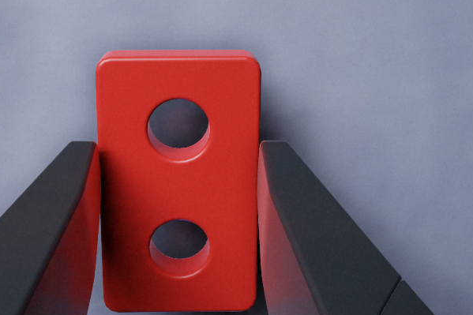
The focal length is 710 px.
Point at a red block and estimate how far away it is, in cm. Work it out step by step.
Position in the image: (203, 175)
Edges: (178, 49), (178, 311)
Size in pixels = 311 - 49 = 262 px
True size ≈ 4.4 cm
Distance = focal length * true size / size in pixels = 710 * 4.4 / 262 = 11.9 cm
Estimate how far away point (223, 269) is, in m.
0.117
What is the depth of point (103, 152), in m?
0.112
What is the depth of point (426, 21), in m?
0.124
